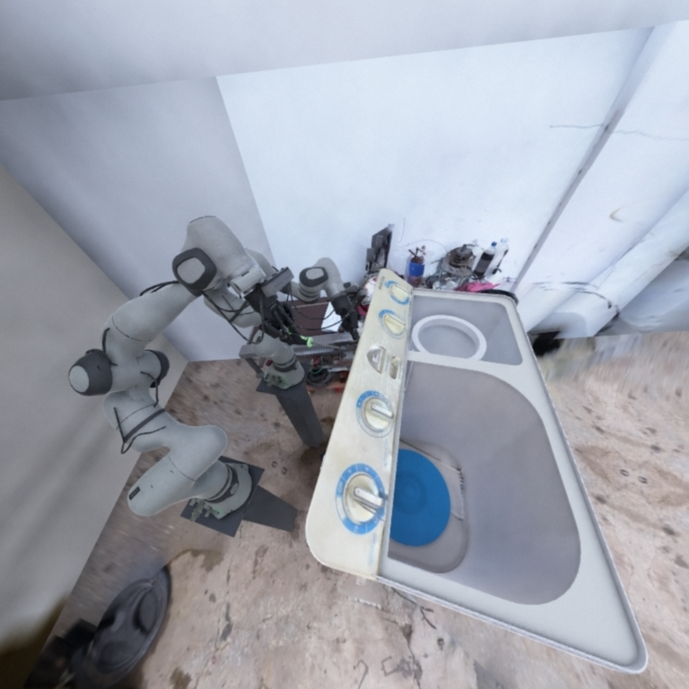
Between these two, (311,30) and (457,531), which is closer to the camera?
(457,531)

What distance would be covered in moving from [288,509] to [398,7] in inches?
101.19

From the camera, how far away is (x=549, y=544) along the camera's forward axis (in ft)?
1.214

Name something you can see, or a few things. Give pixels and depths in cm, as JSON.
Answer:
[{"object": "motor assembly", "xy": [452, 262], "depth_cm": 157.8}, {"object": "washing machine", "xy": [408, 466], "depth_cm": 81.9}]

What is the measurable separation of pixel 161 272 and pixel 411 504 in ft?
7.373

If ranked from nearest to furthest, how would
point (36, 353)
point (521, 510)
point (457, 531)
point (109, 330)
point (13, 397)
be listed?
1. point (521, 510)
2. point (109, 330)
3. point (457, 531)
4. point (13, 397)
5. point (36, 353)

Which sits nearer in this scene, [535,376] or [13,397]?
[535,376]

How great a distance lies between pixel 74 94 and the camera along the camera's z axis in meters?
1.086

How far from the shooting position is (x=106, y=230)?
1.536 metres

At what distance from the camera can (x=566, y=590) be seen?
0.937 ft

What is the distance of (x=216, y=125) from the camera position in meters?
1.177

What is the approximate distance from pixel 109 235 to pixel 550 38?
2.682 meters

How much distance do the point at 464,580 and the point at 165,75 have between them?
2.165 meters

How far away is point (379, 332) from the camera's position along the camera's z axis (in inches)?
21.39

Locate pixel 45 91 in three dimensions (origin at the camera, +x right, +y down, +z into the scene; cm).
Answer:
(-143.4, -121.1, 107.7)

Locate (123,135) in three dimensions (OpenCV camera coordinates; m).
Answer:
(-1.178, -1.111, 1.197)

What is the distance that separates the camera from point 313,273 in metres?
0.869

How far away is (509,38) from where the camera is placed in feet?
3.285
